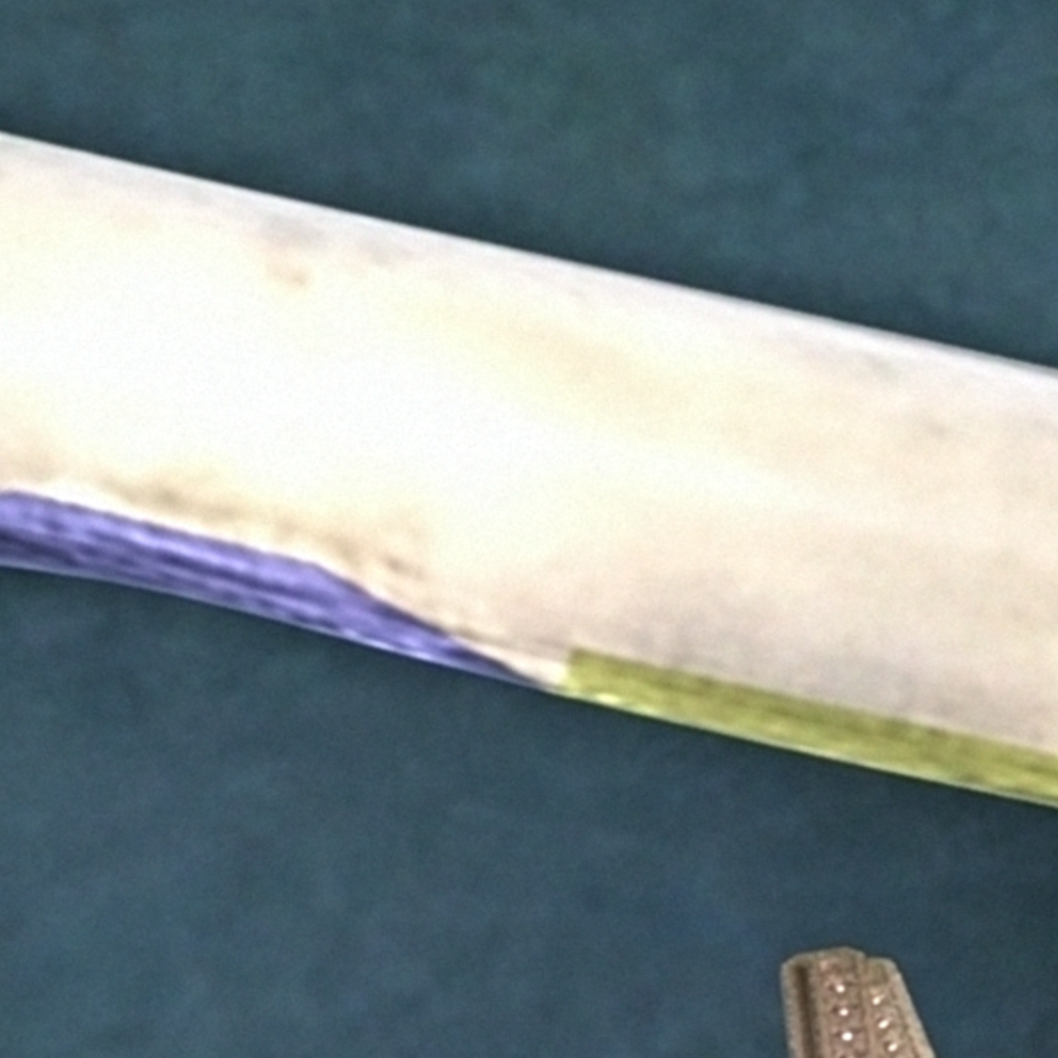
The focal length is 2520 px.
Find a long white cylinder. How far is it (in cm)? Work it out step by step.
Position in the image: (815, 495)
Edges: (750, 739), (838, 320)
Apparent size = √((838 − 750)² + (739 − 320)²) = 428 px
True size ≈ 3.6 cm
Distance = focal length × true size ÷ apparent size = 2520 × 3.6 ÷ 428 = 21.2 cm
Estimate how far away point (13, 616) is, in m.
0.241
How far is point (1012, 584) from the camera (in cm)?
20.5
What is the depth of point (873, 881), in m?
0.245
